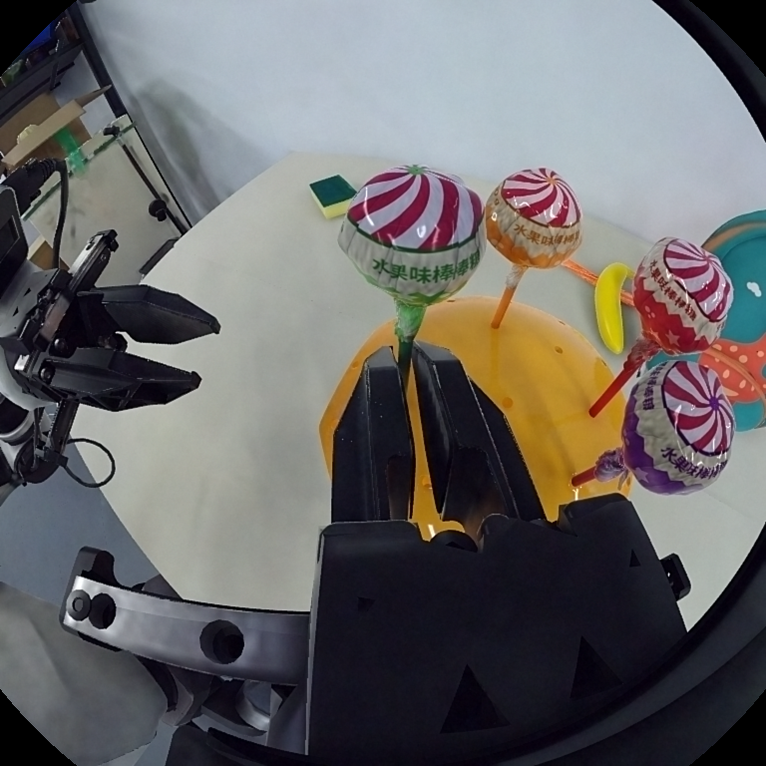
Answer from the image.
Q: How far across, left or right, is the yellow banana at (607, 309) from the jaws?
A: 11.5in to the right
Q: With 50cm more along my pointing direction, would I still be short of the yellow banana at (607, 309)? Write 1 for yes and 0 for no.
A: 0
